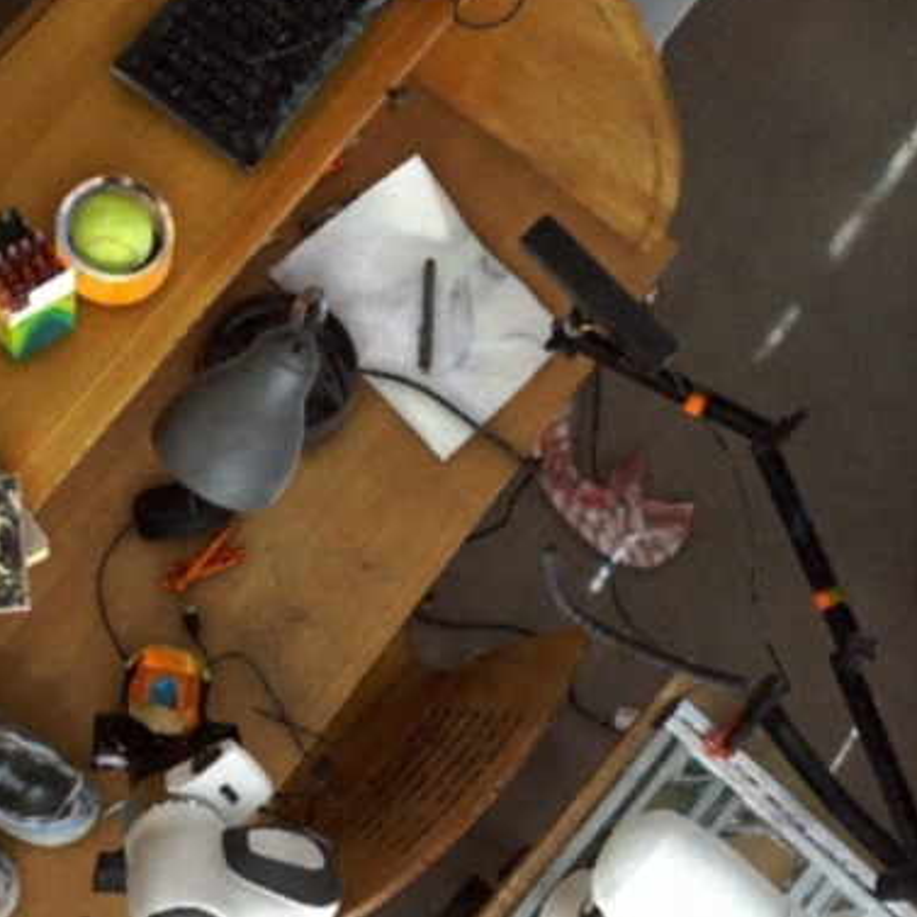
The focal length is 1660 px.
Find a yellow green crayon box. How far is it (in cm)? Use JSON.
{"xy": [42, 312], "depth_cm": 122.3}
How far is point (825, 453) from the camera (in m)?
2.70
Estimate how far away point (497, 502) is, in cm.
256.2
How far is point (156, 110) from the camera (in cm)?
136.7
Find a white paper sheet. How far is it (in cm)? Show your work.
Location: (468, 297)
Endpoints: (340, 211), (503, 405)
Size in the image = √((503 - 340)² + (405 - 211)²) = 253 px
Real size ≈ 27.6 cm
Distance = focal length · real size / size in the image = 1660 · 27.6 / 253 = 181.1 cm
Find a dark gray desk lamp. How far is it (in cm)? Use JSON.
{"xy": [220, 424], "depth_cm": 135.1}
